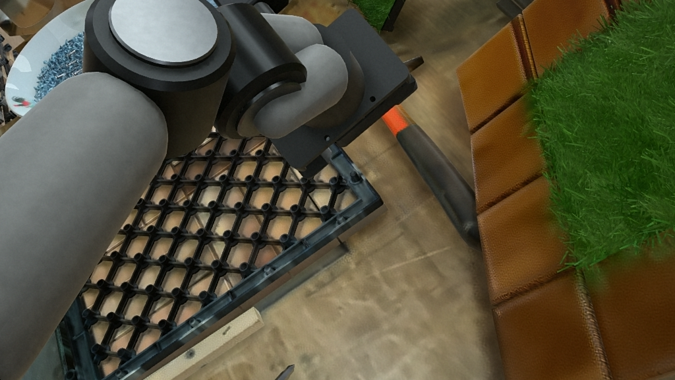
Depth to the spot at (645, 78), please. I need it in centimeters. 42.0
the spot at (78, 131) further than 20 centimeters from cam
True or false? True.
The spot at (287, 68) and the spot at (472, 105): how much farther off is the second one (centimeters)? 22.7
